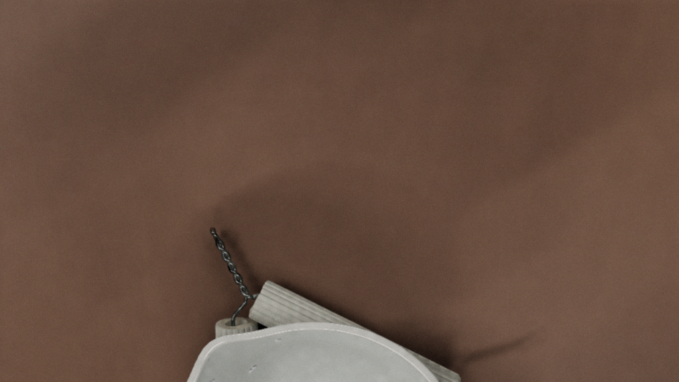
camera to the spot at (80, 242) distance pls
7.7 inches.
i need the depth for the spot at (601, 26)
7.2 inches.
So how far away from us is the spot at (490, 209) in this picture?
7.4 inches.
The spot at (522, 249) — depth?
7.5 inches.
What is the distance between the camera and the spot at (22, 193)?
7.7 inches.
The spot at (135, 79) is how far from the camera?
7.5 inches.
